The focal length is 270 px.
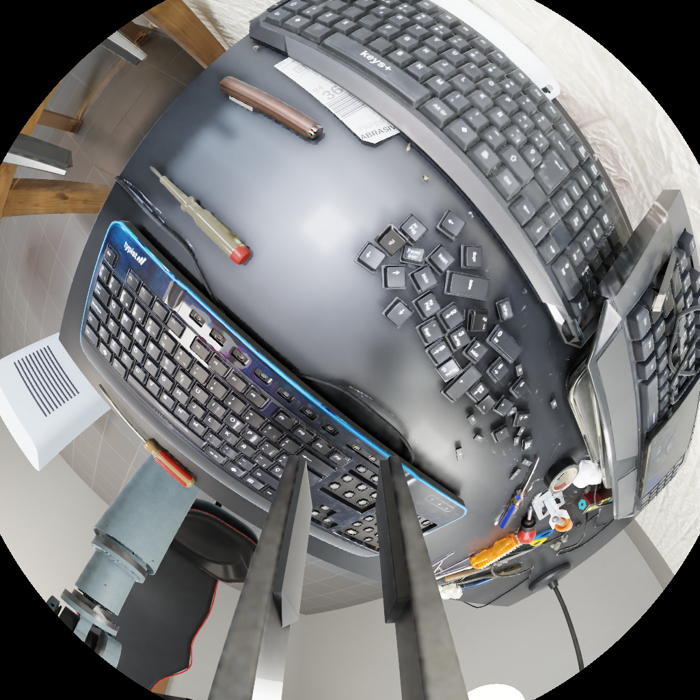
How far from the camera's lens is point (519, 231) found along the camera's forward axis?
16.1cm

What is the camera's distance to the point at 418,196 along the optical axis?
17.1 centimetres

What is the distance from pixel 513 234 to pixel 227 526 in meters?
1.00

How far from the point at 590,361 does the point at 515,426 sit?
0.11 meters

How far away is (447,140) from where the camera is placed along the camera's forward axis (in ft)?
0.47

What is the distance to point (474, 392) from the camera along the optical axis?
21.2 cm

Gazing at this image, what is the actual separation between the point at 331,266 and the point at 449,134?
0.13m

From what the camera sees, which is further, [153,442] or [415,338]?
[153,442]

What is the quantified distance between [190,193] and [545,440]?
0.43 meters

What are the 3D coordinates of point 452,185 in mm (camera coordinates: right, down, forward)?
(76, -122, 167)

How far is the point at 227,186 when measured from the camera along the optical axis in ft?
0.55

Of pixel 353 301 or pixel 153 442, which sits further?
pixel 153 442

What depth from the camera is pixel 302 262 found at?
189 millimetres

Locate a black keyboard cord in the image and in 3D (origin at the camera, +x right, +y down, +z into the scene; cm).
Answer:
[137,202], at (-18.0, -12.6, 15.7)

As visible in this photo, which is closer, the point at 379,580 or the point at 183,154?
the point at 183,154

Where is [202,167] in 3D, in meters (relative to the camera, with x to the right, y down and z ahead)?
(-0.118, -0.146, 0.161)

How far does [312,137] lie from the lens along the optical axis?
0.15m

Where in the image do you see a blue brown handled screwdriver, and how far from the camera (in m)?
(519, 497), 0.256 m

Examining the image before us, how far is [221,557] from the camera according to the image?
79.3 cm
